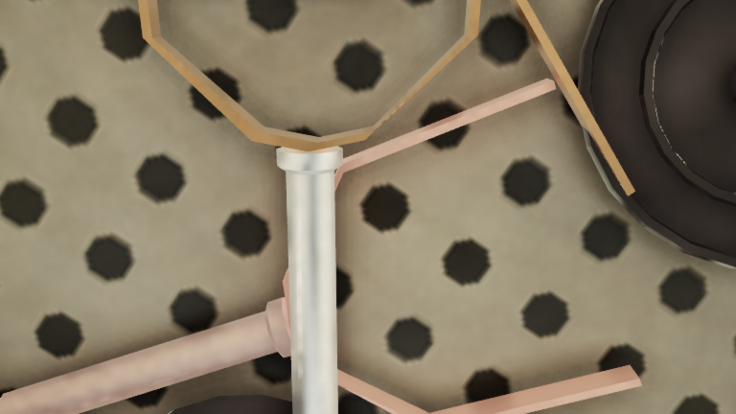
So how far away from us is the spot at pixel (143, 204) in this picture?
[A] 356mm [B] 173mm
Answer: B
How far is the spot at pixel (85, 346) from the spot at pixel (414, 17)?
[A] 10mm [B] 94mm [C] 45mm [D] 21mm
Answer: B
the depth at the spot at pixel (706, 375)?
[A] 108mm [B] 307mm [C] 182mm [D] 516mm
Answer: C
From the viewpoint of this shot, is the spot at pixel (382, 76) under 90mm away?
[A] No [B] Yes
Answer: A
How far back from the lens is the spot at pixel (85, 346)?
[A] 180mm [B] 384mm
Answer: A
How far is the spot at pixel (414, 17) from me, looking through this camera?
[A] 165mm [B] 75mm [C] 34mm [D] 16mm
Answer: A
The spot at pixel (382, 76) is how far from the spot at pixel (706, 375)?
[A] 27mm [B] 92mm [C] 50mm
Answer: B
